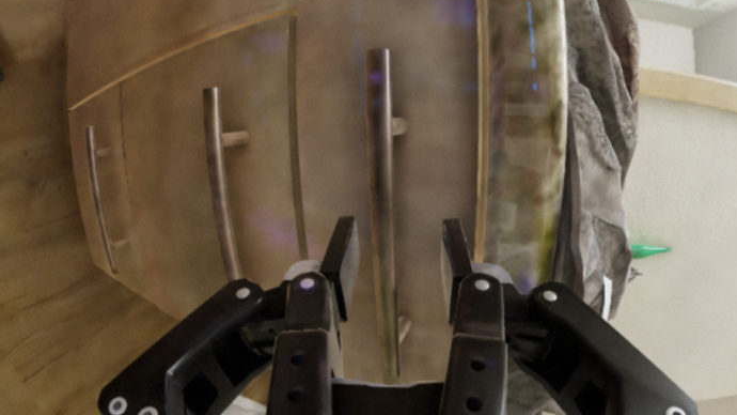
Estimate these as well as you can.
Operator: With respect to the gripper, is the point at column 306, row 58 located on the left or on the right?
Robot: left
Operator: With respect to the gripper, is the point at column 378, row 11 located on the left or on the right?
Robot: left
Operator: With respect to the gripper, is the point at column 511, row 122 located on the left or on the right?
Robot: right
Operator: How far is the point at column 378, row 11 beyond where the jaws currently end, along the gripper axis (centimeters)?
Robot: ~8 centimeters
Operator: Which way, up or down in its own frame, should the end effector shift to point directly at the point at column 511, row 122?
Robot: up
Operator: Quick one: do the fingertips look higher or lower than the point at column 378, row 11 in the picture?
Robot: lower
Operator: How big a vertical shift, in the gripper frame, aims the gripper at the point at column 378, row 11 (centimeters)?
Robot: up by 9 centimeters
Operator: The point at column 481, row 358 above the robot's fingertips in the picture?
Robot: no
